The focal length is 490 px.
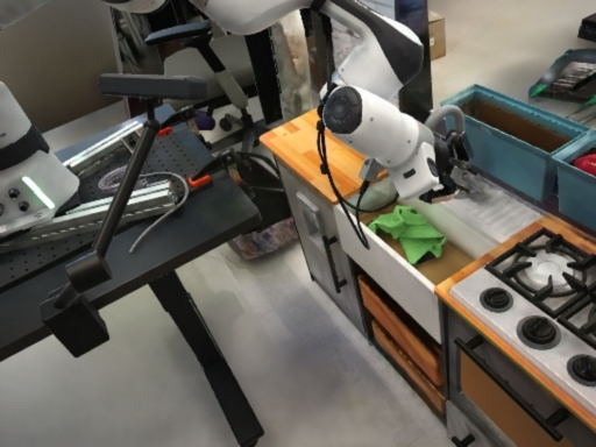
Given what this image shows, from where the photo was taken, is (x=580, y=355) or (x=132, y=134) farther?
(x=132, y=134)

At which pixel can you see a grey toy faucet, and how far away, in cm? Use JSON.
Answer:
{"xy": [431, 119], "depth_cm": 86.6}

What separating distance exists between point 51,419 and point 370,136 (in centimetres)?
139.8

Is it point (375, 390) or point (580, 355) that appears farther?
point (375, 390)

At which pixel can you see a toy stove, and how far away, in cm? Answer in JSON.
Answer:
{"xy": [554, 263], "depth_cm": 81.1}

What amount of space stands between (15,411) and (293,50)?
151.4 centimetres

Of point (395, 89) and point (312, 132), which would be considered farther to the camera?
point (312, 132)

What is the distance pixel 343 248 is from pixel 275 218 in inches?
24.63

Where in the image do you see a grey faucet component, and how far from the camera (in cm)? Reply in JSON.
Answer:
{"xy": [469, 183], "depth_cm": 93.5}

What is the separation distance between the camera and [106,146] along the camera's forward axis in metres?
1.08

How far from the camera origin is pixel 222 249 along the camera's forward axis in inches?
76.25

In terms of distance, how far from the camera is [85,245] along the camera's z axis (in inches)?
35.27

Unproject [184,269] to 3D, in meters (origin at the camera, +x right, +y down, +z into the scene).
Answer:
(-0.438, 0.178, 1.901)

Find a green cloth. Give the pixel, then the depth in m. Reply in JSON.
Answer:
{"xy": [413, 232], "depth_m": 1.066}

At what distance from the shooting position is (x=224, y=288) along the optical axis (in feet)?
5.83

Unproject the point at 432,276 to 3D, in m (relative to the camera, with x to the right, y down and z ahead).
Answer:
(0.268, 0.106, 0.981)

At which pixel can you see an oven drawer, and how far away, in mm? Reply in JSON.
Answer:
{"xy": [472, 433], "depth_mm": 1044}

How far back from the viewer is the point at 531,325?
0.73 m

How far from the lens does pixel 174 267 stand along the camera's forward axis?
2.766ft

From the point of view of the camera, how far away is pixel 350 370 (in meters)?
1.42

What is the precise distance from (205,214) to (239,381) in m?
0.75

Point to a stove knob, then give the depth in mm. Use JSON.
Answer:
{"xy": [588, 370], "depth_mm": 658}

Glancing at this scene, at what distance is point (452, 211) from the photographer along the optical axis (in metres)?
0.99
